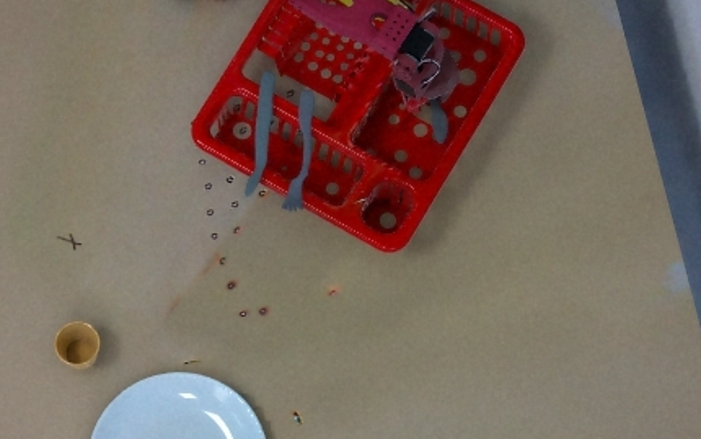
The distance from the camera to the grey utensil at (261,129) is 3.35 meters.
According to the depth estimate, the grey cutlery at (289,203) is 3.32 meters from the camera.
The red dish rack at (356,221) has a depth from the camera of 3.33 meters.
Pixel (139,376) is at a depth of 3.35 meters.
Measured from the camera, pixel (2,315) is 3.37 meters away.
